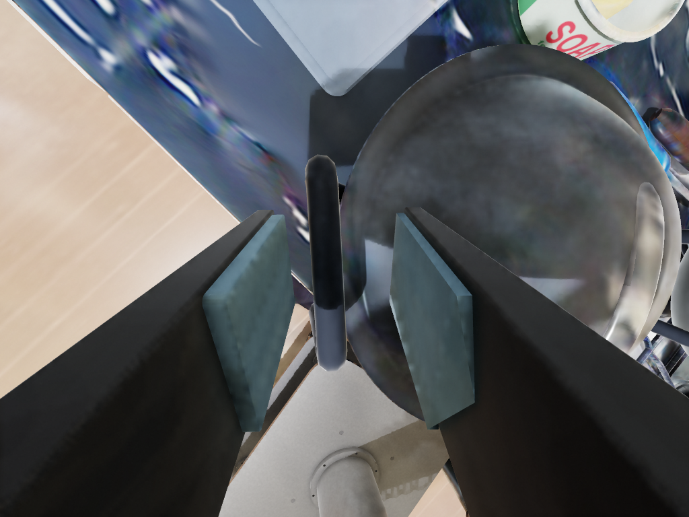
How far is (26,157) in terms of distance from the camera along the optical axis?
0.786m

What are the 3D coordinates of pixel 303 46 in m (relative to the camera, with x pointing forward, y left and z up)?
(0.185, 0.030, 0.155)

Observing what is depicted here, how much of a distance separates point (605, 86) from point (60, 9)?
31.0 centimetres

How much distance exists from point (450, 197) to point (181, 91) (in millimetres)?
195

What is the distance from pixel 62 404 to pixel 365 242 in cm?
9.3

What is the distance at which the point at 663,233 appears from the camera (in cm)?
8.3

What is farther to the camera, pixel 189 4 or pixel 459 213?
pixel 189 4

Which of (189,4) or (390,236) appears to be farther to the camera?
(189,4)

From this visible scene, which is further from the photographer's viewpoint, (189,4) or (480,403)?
(189,4)

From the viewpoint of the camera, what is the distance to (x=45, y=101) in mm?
779

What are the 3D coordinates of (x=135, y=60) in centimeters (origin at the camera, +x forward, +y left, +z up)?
(16.6, 13.7, 13.0)

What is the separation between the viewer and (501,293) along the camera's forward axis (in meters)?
0.030

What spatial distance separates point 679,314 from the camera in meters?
0.321

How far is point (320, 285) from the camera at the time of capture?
7.2cm

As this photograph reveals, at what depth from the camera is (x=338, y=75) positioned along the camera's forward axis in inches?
7.64

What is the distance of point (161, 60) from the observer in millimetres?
169

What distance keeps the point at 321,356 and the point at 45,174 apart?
1226 mm

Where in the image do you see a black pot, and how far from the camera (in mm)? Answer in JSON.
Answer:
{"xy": [323, 252], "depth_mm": 70}
